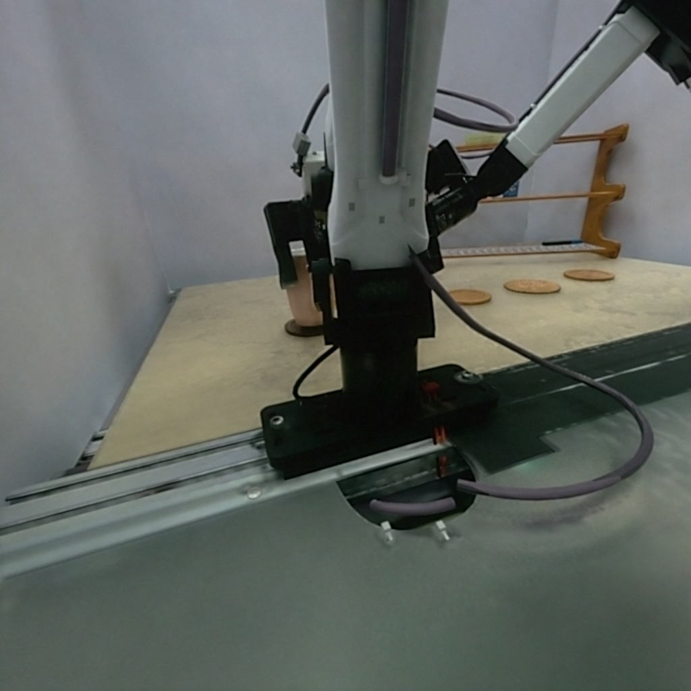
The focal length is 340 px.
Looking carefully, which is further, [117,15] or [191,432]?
[117,15]

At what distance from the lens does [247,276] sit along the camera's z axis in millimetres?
981

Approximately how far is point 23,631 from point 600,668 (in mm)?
273

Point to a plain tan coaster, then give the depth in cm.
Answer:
(606,276), 70.2 cm

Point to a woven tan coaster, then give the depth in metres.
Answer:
[530,285], 0.677 metres

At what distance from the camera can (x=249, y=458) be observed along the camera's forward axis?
28.1 cm

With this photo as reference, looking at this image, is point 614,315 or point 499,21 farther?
point 499,21

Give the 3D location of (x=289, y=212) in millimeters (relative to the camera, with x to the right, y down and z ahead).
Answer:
(-70, -168, 426)

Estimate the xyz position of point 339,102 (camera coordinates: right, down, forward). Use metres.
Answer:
(-0.002, -0.105, 0.147)

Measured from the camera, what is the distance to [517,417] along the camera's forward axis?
0.299m

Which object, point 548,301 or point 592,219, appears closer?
point 548,301

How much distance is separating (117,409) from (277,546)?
30.0cm

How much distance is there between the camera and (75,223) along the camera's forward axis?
0.465 meters

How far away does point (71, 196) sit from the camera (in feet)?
1.530

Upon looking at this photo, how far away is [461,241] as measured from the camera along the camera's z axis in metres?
1.156

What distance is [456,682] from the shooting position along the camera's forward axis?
142 mm

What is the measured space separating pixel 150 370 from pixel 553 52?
1.385 m

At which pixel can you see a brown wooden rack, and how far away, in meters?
(600, 188), 0.922 meters

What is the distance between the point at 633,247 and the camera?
2.962 feet

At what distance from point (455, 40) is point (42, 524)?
128.7 cm
